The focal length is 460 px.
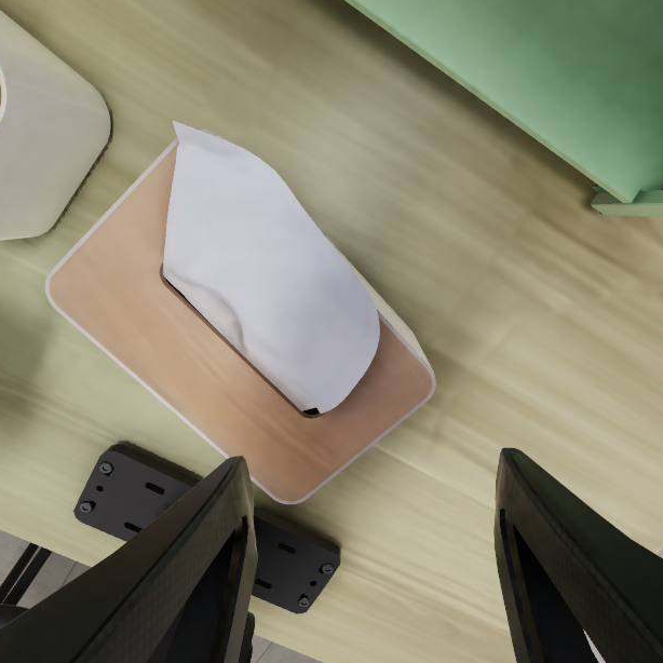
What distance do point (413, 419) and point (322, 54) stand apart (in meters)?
0.25

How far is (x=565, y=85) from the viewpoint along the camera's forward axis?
0.22 meters

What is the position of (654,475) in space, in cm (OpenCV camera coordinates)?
(26.9, 11.9, 34.2)

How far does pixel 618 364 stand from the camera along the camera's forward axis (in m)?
0.32

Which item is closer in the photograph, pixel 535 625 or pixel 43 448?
pixel 535 625

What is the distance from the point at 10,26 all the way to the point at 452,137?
0.835 feet

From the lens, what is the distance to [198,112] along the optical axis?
0.987 feet

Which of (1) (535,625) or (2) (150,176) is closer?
(1) (535,625)

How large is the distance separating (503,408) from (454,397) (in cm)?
4.0

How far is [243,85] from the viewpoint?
294 millimetres

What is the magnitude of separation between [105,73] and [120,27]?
0.03 metres

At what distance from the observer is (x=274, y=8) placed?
28.1 cm

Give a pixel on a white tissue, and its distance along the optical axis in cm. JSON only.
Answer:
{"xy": [256, 231], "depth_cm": 21.4}

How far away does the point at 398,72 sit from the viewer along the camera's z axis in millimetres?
284

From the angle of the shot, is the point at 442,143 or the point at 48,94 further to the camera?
the point at 442,143

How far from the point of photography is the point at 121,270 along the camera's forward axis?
24.2cm

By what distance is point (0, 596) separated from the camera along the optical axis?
1049 mm

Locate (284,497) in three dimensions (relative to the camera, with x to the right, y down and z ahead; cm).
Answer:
(-2.5, 9.8, 27.1)

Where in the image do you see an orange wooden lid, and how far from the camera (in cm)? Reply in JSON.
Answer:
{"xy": [264, 428], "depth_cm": 26.0}

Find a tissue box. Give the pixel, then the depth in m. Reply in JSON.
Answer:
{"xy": [66, 118], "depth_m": 0.262}
